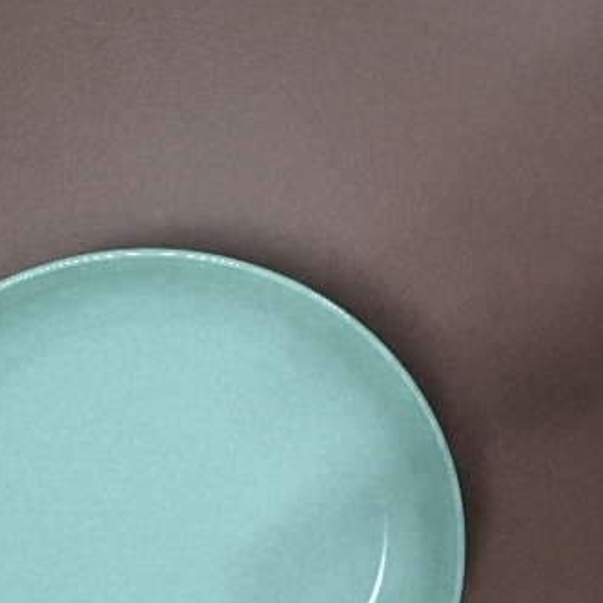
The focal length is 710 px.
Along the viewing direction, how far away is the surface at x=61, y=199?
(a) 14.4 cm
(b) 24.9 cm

b

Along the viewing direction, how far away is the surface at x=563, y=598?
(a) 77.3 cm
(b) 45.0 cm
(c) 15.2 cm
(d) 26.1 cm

d

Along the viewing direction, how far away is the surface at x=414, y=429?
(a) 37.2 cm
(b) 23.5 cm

b

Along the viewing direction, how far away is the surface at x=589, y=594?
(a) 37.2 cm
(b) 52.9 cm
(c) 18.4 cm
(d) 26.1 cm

d

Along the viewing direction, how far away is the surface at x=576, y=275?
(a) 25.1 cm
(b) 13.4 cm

a

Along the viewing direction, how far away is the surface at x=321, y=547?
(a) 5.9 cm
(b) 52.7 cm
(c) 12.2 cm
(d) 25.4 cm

d

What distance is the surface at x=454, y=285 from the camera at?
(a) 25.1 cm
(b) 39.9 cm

a

